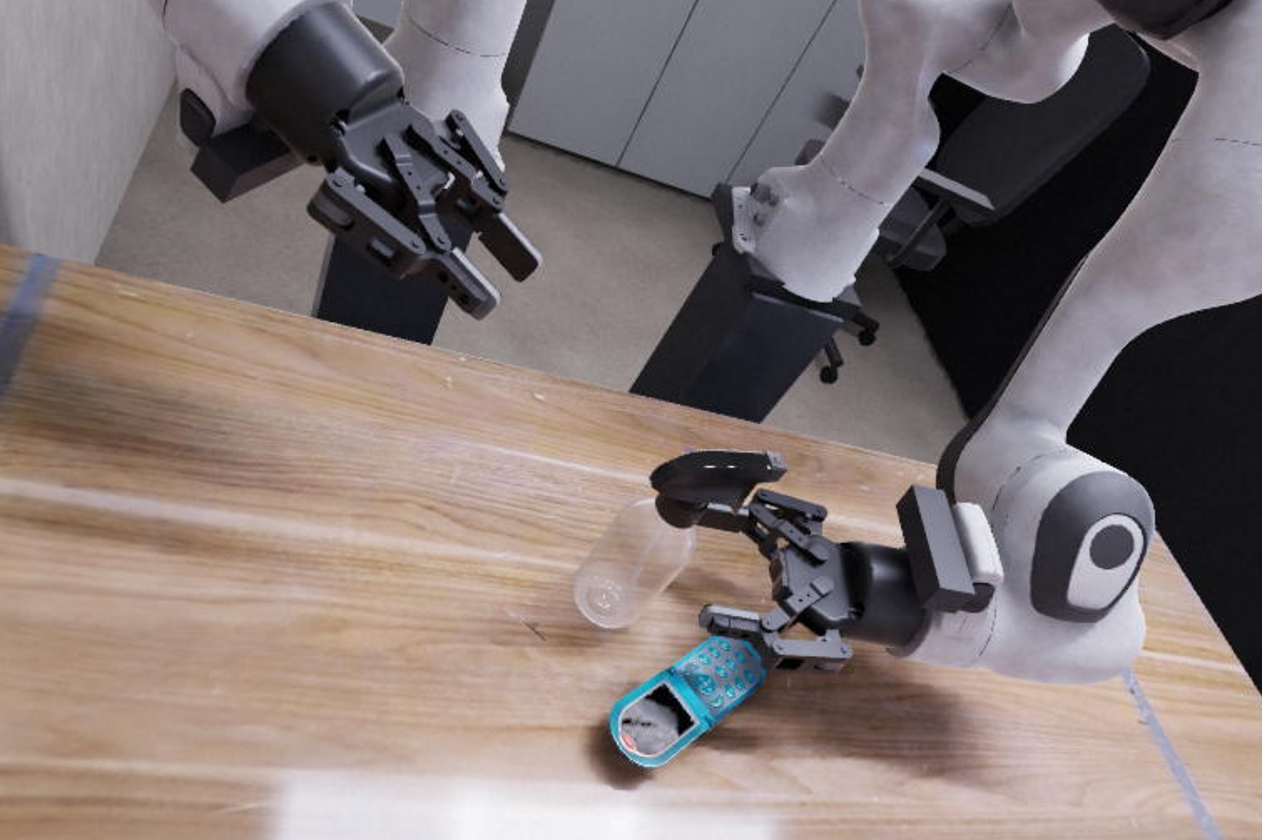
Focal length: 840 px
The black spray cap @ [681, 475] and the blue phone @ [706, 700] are 7 in apart.
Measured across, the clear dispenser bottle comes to 2 in.
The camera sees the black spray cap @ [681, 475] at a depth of 21 in.
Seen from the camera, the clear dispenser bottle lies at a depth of 23 in.
